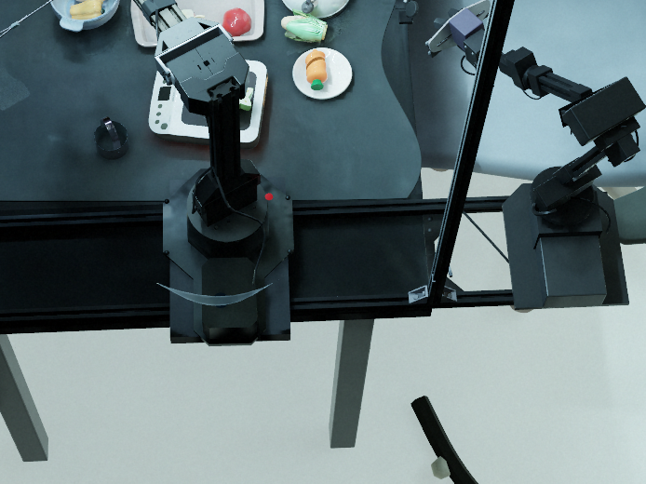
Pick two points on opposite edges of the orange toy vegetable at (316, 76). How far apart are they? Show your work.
Actual span ≈ 4.9 cm
Edges: (316, 60), (316, 90)
Span in the image = 90 - 60 = 30 px
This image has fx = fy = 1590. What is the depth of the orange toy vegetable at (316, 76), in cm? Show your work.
Distance from the camera = focal length × actual span / span in the image = 1590 × 4.9 / 30 = 259.7 cm
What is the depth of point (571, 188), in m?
2.401
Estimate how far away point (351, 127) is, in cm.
261.7
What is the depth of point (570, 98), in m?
2.242
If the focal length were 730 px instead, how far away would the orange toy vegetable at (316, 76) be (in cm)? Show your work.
Distance from the camera = focal length × actual span / span in the image = 730 × 4.9 / 30 = 119.2 cm
